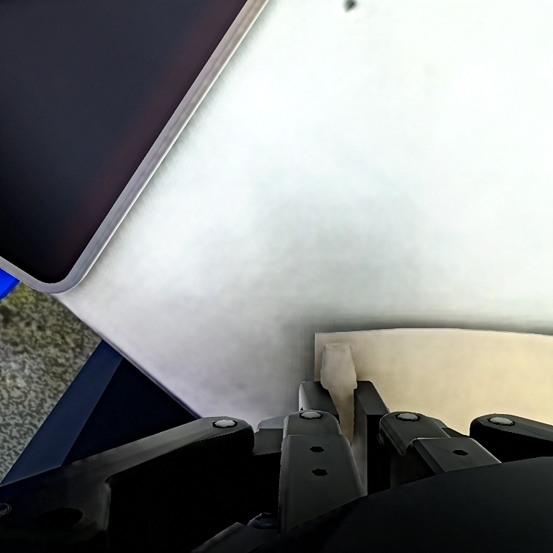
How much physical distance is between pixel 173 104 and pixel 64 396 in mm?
534

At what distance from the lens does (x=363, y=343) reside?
0.158m

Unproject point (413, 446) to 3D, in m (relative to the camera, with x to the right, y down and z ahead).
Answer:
(0.023, 0.029, 0.092)

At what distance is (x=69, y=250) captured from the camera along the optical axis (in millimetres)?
160

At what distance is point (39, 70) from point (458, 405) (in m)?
0.155

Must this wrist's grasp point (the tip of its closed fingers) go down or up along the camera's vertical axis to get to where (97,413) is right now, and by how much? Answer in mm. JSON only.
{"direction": "down", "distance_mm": 74}

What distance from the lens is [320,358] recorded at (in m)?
0.158

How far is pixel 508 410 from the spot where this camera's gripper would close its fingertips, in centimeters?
5.6

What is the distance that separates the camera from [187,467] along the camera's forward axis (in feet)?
0.318

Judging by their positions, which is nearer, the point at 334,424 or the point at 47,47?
the point at 334,424

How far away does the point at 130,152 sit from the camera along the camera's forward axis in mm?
152

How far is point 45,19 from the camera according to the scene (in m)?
0.141

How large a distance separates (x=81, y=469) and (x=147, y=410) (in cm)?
45.8

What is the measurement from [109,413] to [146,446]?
0.402 metres

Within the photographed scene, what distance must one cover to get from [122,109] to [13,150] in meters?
0.033

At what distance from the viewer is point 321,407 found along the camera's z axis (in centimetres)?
13.2

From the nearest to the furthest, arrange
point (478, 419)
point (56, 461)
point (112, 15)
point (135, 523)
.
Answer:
point (135, 523)
point (478, 419)
point (112, 15)
point (56, 461)

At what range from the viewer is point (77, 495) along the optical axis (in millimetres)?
77

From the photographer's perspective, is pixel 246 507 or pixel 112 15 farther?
pixel 112 15

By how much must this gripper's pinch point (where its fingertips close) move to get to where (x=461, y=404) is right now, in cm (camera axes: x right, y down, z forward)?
(4.0, -0.2, 0.9)

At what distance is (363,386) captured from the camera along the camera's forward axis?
0.152 m

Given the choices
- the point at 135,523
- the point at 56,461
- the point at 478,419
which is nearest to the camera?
the point at 135,523

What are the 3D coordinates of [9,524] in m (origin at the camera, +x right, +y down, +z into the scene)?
(-0.034, 0.031, 0.069)

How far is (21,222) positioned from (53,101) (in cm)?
3.6

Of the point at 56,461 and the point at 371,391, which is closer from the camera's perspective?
the point at 371,391

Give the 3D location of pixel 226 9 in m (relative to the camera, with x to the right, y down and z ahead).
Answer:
(-0.013, -0.069, 0.141)

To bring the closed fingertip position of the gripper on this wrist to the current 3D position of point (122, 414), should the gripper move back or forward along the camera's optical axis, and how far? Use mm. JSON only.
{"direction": "forward", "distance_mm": 325}
